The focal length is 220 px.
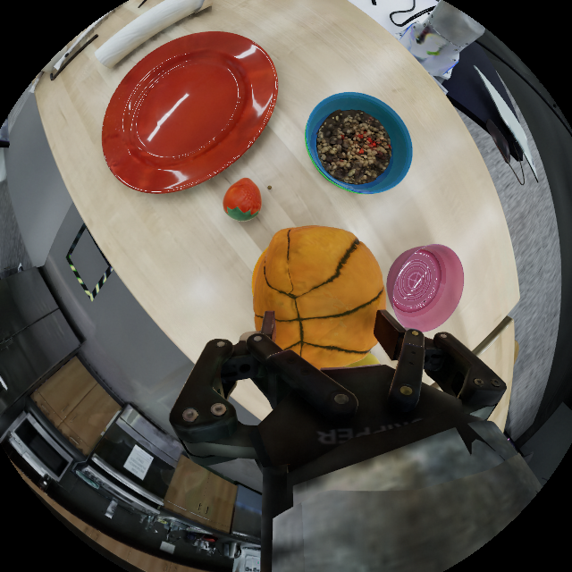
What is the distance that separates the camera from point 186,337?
31.5cm

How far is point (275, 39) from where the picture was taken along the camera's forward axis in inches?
7.13

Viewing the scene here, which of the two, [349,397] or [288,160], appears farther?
[288,160]

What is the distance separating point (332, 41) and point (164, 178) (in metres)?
0.315

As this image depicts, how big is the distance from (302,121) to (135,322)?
169.5cm

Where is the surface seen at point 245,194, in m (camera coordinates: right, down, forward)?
(-0.042, -0.095, 0.217)

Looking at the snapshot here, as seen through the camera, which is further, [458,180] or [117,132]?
[458,180]

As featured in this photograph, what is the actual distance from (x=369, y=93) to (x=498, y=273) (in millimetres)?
378

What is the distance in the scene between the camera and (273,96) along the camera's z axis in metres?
0.195

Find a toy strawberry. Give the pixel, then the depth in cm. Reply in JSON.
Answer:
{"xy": [244, 190], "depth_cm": 21.7}

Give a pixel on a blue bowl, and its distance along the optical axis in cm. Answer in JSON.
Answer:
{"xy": [353, 102], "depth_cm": 18.6}

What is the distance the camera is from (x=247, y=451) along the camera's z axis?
0.199 feet

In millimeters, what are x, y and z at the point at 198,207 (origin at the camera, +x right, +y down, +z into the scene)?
(-111, -99, 259)

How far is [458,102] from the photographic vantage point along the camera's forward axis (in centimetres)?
34.6

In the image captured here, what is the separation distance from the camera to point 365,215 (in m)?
0.264

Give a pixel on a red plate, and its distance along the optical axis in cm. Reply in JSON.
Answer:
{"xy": [161, 122], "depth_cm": 21.5}

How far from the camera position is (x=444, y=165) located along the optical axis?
23.8 centimetres

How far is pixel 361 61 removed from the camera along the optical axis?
0.192 meters

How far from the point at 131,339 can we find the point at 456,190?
6.451 ft

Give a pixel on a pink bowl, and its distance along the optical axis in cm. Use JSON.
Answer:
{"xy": [440, 276], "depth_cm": 28.2}
